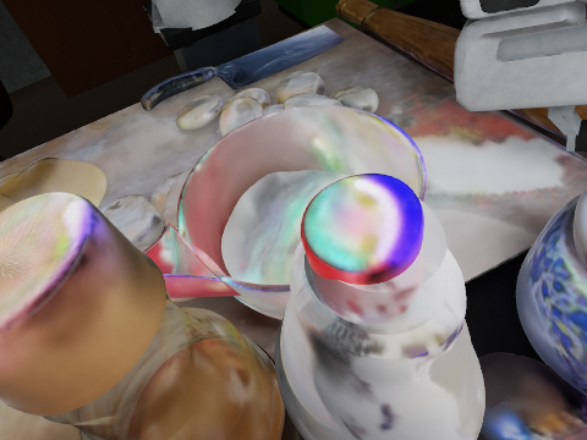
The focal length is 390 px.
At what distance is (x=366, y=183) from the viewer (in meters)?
0.097

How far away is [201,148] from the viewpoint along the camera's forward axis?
45.0cm

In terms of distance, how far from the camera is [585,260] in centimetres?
20.2

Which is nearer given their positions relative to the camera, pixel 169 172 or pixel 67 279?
pixel 67 279

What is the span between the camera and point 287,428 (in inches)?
6.54

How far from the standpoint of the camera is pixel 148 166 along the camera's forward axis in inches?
17.52

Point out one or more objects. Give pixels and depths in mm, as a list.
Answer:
- cleaver (316,43): 554 mm

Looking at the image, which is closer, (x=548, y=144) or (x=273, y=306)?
(x=273, y=306)

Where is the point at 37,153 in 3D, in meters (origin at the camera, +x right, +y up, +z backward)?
(-0.351, 0.091, -0.505)

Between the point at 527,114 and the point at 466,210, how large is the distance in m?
0.129

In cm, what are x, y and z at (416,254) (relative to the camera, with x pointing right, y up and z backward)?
(2.6, -0.8, -8.7)

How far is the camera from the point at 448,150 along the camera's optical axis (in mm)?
383

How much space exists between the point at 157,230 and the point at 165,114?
0.219 metres

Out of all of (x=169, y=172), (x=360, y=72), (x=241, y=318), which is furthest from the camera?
(x=360, y=72)

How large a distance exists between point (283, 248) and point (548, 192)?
0.737 ft

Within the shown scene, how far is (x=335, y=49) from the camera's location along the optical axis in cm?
53.9

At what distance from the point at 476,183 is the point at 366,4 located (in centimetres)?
36.7

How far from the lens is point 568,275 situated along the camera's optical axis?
21.2 centimetres
